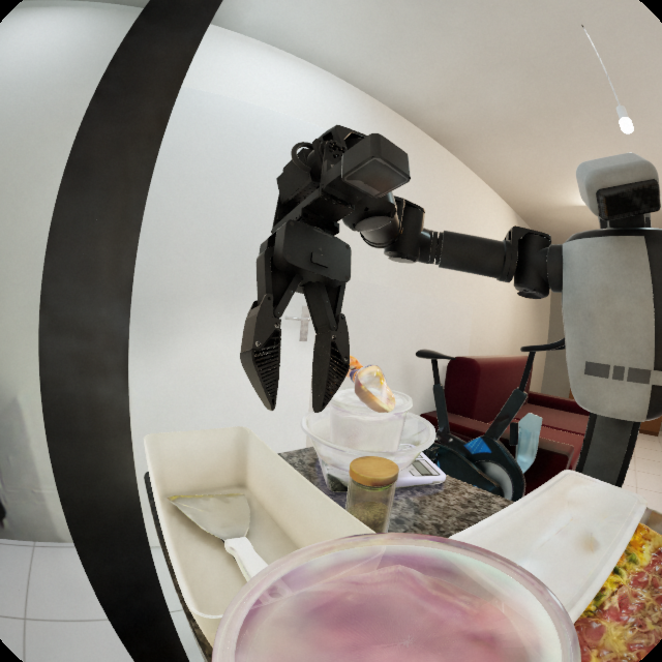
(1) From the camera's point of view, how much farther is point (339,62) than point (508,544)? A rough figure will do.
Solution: 111 cm.
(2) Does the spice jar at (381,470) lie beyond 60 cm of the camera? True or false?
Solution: False.
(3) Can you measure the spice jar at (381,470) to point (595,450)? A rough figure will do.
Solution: 66 cm.
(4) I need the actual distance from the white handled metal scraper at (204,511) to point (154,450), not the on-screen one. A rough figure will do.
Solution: 11 cm.
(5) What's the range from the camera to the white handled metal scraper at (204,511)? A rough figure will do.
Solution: 35 cm.
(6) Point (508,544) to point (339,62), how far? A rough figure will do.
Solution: 214 cm.
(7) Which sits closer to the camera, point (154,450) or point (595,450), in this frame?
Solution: Point (154,450).
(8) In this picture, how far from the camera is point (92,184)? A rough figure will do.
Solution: 30 cm.
